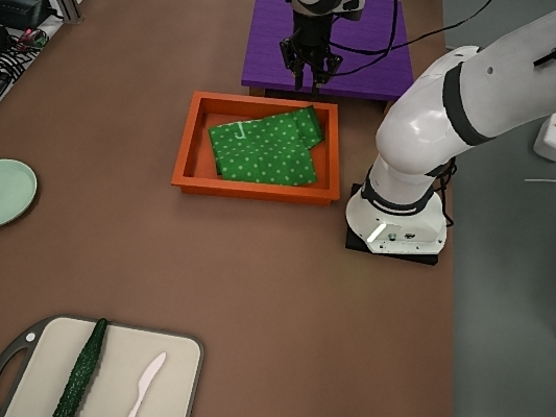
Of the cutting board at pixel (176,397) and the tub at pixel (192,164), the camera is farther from the tub.
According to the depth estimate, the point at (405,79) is 40.6 in from the camera.
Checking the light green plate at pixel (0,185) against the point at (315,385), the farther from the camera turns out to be the light green plate at pixel (0,185).
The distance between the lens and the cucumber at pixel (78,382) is 25.7 in.
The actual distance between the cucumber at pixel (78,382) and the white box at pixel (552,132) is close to 90.2 in.
